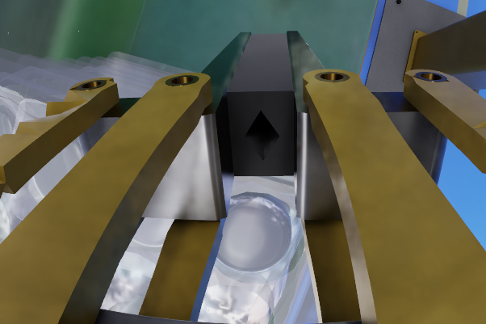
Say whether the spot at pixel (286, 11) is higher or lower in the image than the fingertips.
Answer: higher
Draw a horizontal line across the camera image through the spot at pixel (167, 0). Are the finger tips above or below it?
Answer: below
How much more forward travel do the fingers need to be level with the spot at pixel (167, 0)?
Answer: 310 mm
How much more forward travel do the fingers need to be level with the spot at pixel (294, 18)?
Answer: 302 mm
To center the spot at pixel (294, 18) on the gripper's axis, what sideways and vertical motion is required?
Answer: 23 mm to the right, 22 mm down
